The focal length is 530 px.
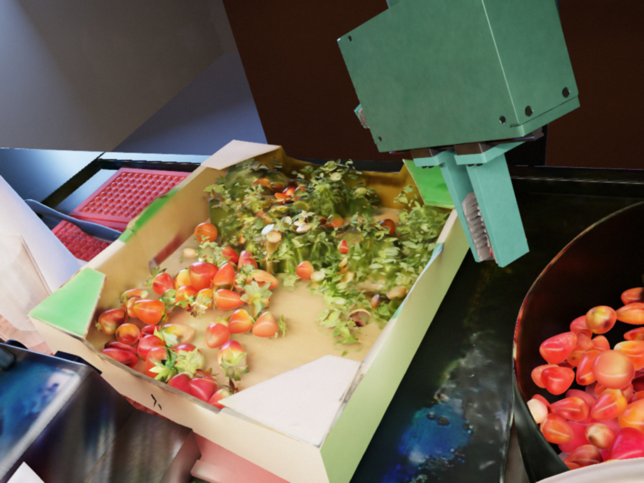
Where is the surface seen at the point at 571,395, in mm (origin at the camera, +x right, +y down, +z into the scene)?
(207, 128, 443)

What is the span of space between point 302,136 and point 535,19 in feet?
6.450

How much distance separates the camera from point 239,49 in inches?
79.80

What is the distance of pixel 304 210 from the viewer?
59.3 centimetres

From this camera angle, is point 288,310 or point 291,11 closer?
point 288,310

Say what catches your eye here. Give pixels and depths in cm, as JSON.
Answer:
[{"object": "strawberry", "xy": [158, 285], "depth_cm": 56.1}]

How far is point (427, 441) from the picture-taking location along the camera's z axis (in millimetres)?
405

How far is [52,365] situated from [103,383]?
3.1 centimetres

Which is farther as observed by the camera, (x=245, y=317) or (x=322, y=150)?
(x=322, y=150)

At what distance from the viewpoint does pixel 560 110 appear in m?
0.276

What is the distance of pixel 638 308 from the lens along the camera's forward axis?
446 millimetres

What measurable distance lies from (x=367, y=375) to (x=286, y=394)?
0.190 ft

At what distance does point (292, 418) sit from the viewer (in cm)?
35.1

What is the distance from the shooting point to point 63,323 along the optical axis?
47.8 cm

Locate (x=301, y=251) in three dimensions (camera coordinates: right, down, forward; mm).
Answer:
(-21, 10, 553)

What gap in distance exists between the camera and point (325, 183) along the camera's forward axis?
0.591 m

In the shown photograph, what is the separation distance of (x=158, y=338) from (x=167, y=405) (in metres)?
0.079

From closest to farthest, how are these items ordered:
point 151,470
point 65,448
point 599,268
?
point 65,448 → point 151,470 → point 599,268
